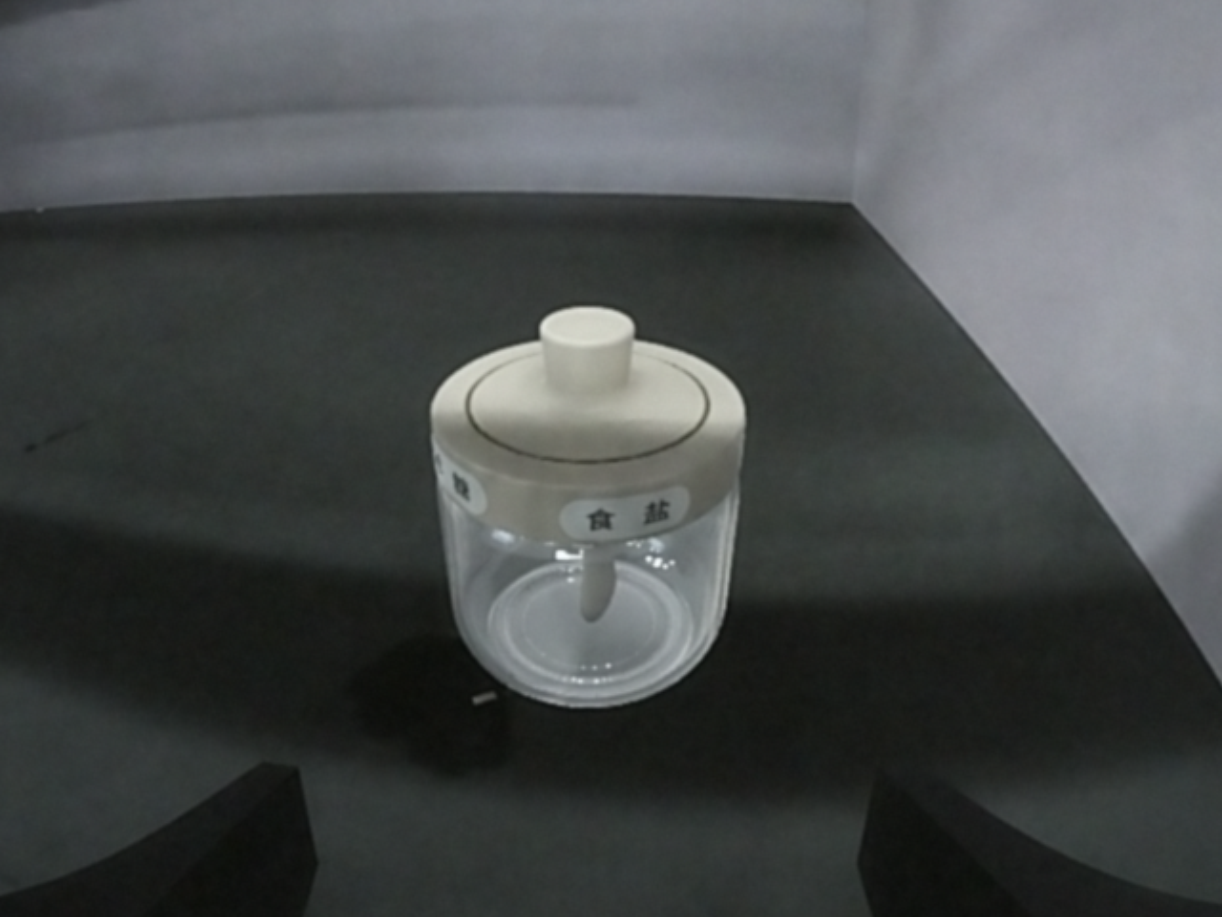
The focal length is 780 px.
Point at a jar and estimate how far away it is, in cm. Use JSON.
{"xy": [537, 541], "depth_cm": 17.1}
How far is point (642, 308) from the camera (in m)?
0.476
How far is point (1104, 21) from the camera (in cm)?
26.4
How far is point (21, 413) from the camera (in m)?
0.347
